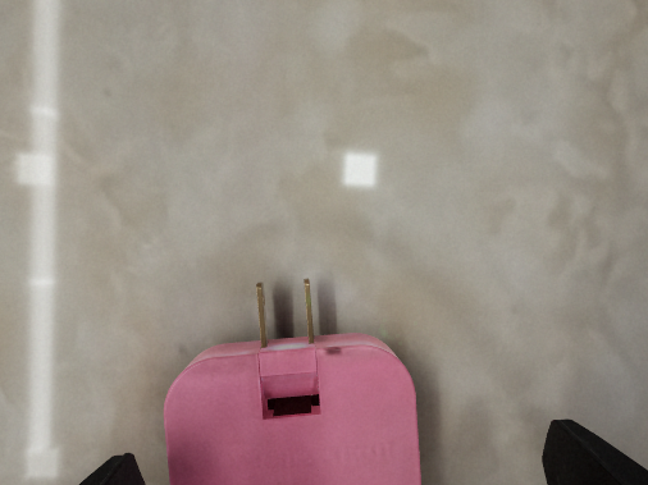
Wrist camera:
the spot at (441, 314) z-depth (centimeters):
12.7
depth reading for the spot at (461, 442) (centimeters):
12.7
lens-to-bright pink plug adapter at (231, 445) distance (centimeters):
10.7
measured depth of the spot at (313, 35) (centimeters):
12.5
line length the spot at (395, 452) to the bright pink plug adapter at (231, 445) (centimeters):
4.2
